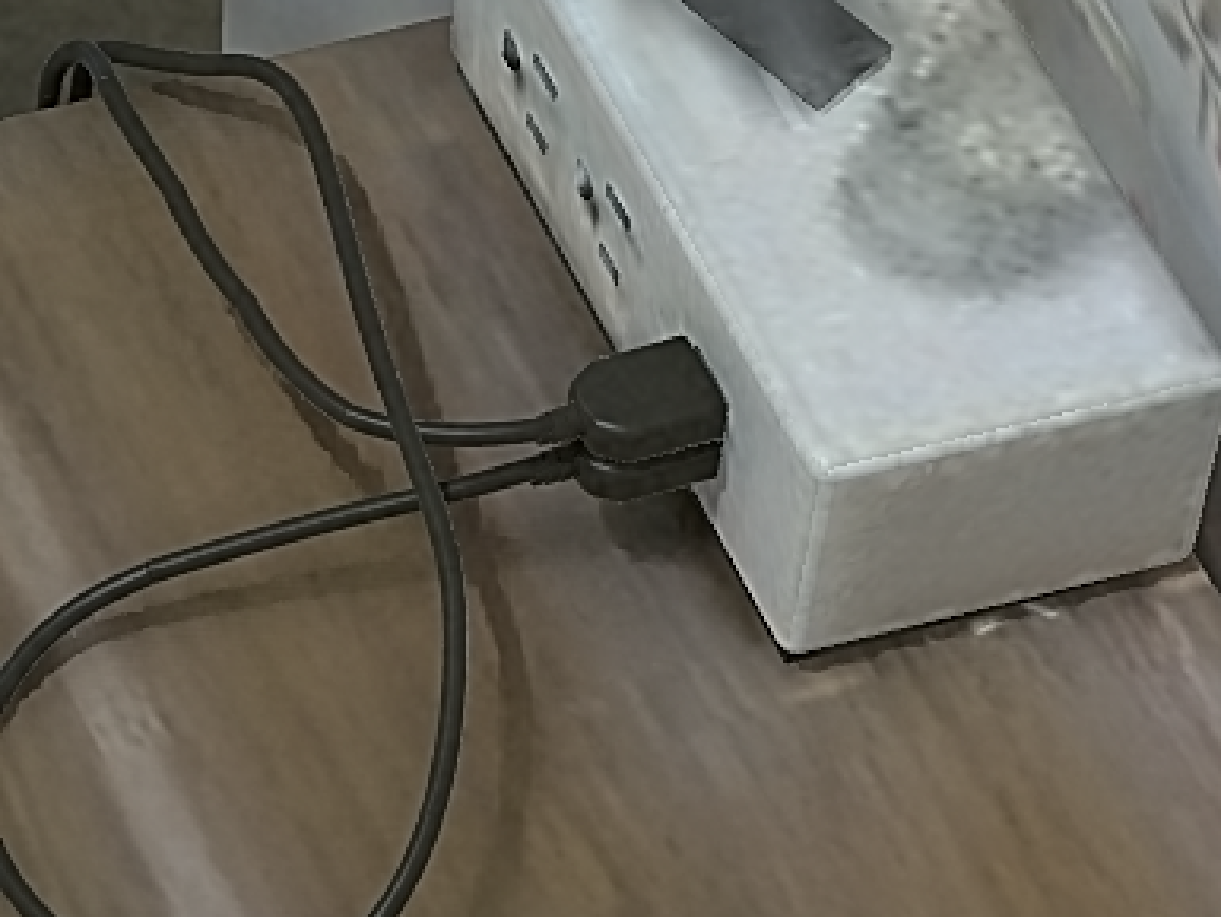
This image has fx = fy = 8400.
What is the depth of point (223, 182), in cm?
134.0
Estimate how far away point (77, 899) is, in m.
1.234
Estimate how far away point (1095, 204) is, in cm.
129.8
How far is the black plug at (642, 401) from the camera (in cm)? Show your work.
Actual size ≈ 2.6 cm
Opposite edges: (552, 425), (716, 383)
Size in pixels = sqrt((716 - 552)^2 + (425 - 383)^2) = 169 px
Distance from the camera = focal length * actual size / size in pixels = 8400 * 2.6 / 169 = 129.2 cm
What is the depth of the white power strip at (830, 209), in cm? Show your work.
Actual size ≈ 8.1 cm
Opposite edges: (603, 336), (1055, 84)
Size in pixels = sqrt((1055 - 603)^2 + (336 - 84)^2) = 518 px
Distance from the camera = focal length * actual size / size in pixels = 8400 * 8.1 / 518 = 131.4 cm
